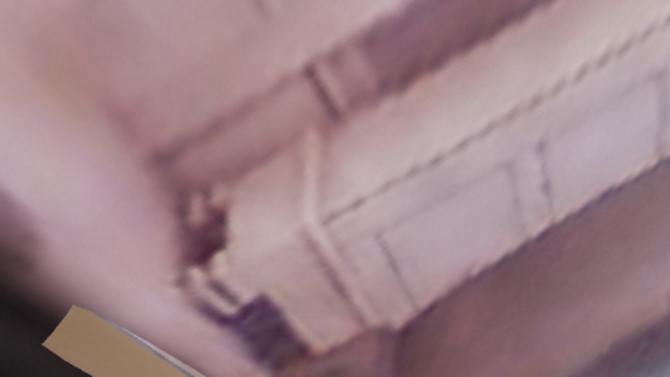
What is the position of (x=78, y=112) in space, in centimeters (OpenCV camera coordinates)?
(-6.9, -2.0, 17.2)

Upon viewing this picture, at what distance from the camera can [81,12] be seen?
6.28 inches

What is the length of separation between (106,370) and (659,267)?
0.272m

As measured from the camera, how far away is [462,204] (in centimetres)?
25.1

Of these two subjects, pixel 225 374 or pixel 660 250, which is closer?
pixel 225 374

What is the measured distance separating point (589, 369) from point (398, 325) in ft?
0.474

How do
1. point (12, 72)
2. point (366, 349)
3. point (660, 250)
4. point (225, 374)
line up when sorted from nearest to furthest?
point (12, 72) < point (225, 374) < point (366, 349) < point (660, 250)

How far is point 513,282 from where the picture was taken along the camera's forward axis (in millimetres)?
296

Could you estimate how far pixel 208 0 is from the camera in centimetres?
16.9

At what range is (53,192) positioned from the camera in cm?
18.2

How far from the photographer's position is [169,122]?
183 millimetres

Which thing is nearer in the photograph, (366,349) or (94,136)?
(94,136)

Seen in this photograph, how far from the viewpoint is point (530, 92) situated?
226 mm

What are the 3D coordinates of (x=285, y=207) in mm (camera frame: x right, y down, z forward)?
(-17, 6, 218)

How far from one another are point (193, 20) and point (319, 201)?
0.077m

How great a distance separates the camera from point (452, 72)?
0.209m

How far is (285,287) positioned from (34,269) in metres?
0.090

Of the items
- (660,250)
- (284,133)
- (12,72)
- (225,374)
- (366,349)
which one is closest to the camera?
(12,72)

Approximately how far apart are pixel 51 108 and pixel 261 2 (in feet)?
0.204

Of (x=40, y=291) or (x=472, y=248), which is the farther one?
(x=472, y=248)

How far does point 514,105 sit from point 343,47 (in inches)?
2.75

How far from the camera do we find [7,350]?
0.213 meters

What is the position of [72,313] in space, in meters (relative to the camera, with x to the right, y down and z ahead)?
(-0.088, 0.042, 0.212)
